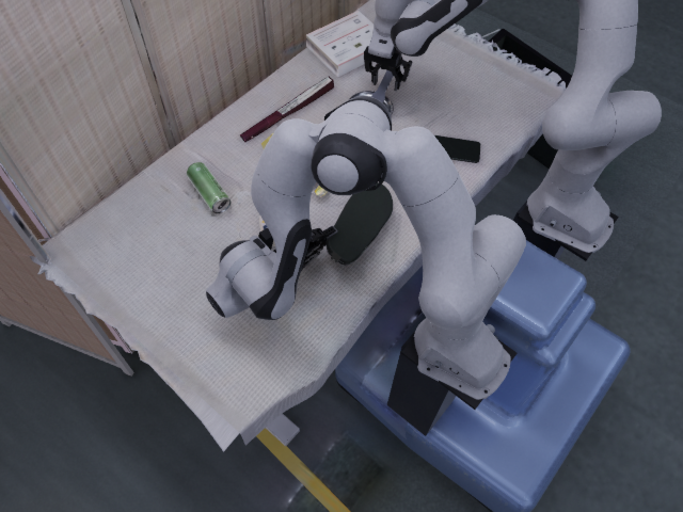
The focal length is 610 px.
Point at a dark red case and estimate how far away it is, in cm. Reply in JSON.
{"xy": [311, 96], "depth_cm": 179.4}
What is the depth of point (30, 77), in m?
1.298
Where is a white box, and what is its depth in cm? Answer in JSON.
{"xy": [340, 43], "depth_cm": 188.3}
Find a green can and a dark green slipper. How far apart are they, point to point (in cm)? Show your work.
Green can: pixel (220, 206), depth ~ 158.0 cm
Dark green slipper: pixel (353, 229), depth ~ 149.3 cm
Difference in the image plane ~ 34.7 cm
Depth difference = 158.0 - 149.3 = 8.7 cm
Distance = sqrt(difference in the image plane**2 + depth difference**2) = sqrt(34.7**2 + 8.7**2) = 35.8 cm
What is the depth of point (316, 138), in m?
1.029
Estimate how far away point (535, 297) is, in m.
1.454
